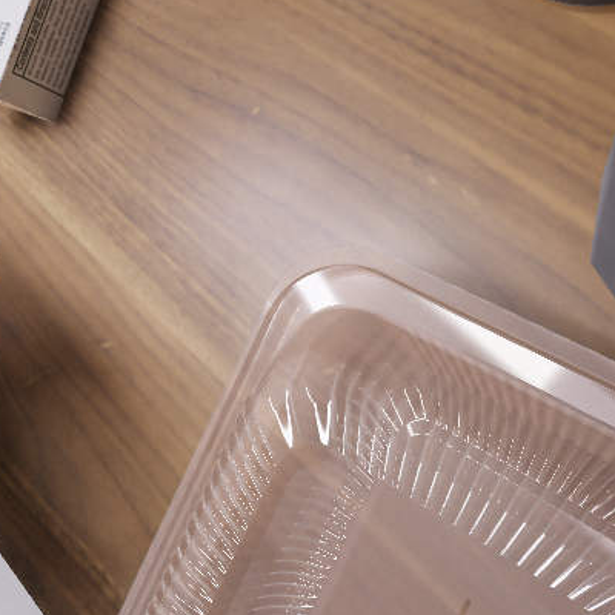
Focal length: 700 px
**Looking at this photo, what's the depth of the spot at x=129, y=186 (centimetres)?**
26.0 centimetres

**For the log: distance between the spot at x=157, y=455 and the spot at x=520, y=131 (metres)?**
0.159 metres

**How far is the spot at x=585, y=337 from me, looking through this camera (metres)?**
0.188 metres

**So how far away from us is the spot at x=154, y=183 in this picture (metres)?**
0.255 metres

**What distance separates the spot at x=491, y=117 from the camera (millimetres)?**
204 millimetres

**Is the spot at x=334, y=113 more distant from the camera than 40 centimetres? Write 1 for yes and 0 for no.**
0

